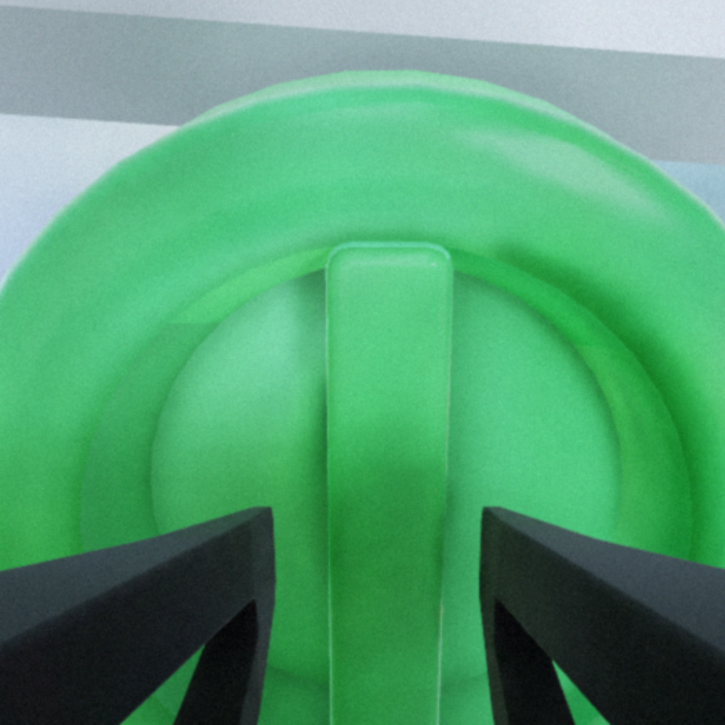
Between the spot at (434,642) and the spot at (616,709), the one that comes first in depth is the spot at (616,709).
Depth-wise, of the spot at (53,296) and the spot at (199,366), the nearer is the spot at (53,296).
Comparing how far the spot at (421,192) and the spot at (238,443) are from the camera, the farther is the spot at (238,443).
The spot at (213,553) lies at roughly 76 millimetres from the camera.
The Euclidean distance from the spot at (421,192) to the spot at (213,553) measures 47 millimetres.
